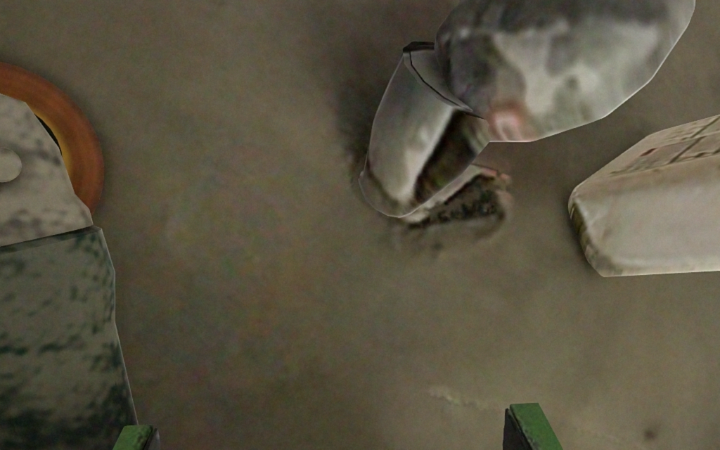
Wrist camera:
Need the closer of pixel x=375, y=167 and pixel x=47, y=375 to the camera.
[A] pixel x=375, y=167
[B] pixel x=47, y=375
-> B
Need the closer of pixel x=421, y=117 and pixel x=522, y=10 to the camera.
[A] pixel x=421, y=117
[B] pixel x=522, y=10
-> B
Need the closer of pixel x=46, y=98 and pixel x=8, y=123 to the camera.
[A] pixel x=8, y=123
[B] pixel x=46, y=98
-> A
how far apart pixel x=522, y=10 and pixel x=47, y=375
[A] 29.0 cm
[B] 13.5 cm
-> A
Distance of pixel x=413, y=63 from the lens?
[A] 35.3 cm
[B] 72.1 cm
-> A
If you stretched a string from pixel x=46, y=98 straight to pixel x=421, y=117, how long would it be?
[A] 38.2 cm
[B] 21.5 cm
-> B
